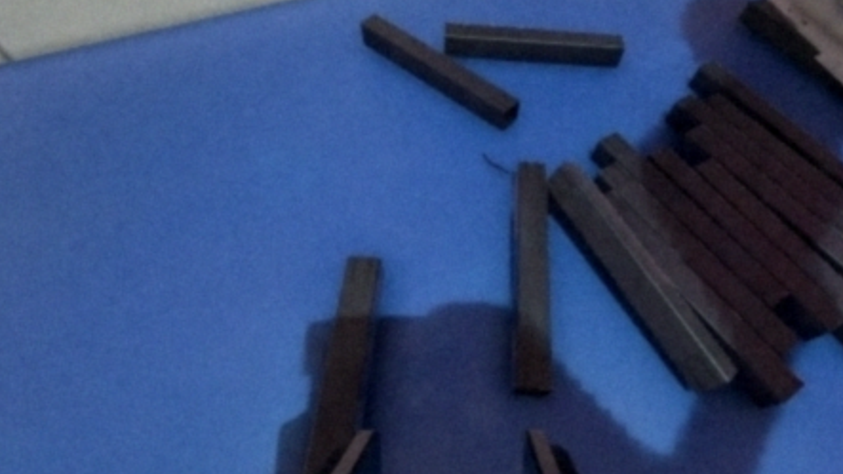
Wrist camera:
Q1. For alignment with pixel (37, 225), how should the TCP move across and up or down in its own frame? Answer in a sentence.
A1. The in-plane displacement from the gripper axis to pixel (37, 225) amounts to 29.2 cm left and 9.0 cm up.

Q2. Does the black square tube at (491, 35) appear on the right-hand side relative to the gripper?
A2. Yes

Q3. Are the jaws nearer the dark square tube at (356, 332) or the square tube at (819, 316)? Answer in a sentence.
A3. For the dark square tube at (356, 332) versus the square tube at (819, 316), the item nearer the tool tip is the dark square tube.

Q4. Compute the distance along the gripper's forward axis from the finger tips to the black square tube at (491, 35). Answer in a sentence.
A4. Ignoring sideways offset, the black square tube at (491, 35) is ahead of the fingertips along the gripper's pointing direction by 25.0 cm.

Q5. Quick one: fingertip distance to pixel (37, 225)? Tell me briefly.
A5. Distance from the fingertips to pixel (37, 225): 33.6 cm.

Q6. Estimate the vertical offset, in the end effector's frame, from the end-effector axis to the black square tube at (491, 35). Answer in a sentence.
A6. Measured in the wrist cam image, the black square tube at (491, 35)'s vertical distance from the end effector's aim line is 26.8 cm up.

